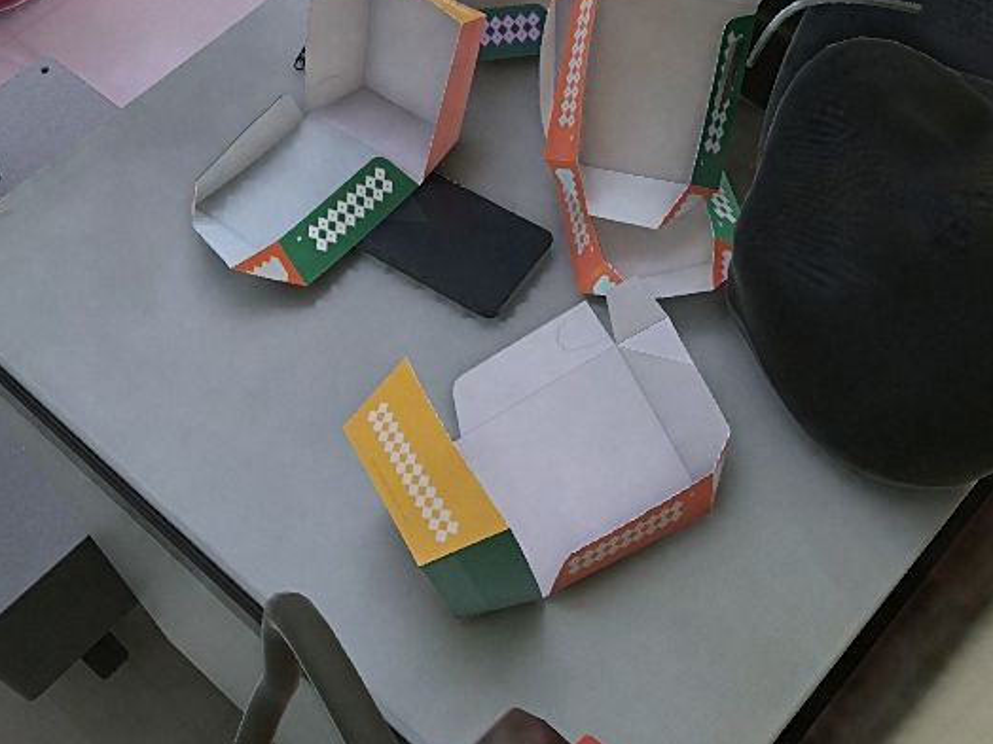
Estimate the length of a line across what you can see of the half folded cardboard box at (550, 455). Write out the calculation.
True span ≈ 14.1 cm
Edge pixels: (498, 353), (606, 564)
Apparent span = √((606 - 498)² + (564 - 353)²) = 237 px
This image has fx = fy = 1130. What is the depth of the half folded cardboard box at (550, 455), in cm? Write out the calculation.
Distance from the camera = focal length · true span / apparent span = 1130 · 14.1 / 237 = 67.2 cm
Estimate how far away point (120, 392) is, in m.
0.69
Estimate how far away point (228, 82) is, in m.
0.80
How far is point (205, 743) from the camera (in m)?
1.43
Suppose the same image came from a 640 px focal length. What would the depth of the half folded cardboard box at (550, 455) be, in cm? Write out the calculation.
Distance from the camera = focal length · true span / apparent span = 640 · 14.1 / 237 = 38.1 cm
